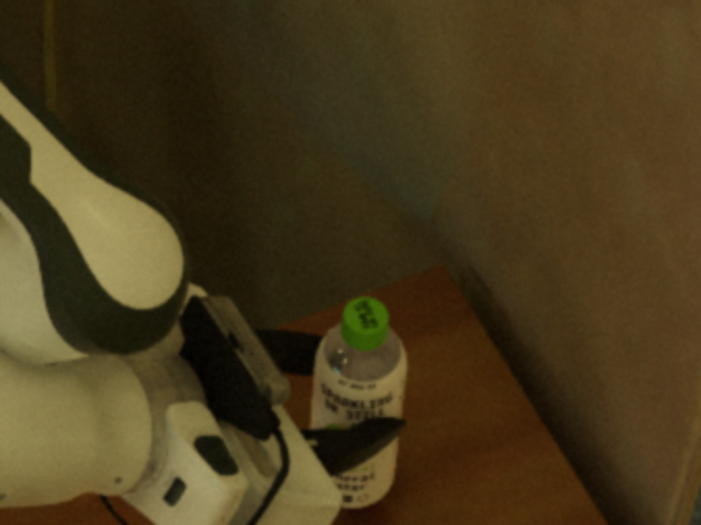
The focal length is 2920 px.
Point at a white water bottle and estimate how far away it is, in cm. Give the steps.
Location: (363, 384)
Opposite edges: (313, 375), (404, 382)
Size in the image = sqrt((404 - 313)**2 + (382 - 375)**2) = 91 px
True size ~ 6.0 cm
Distance from the camera = focal length * true size / size in the image = 2920 * 6.0 / 91 = 192.5 cm
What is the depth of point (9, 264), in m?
1.708
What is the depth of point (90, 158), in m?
1.691
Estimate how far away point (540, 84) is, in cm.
193.6
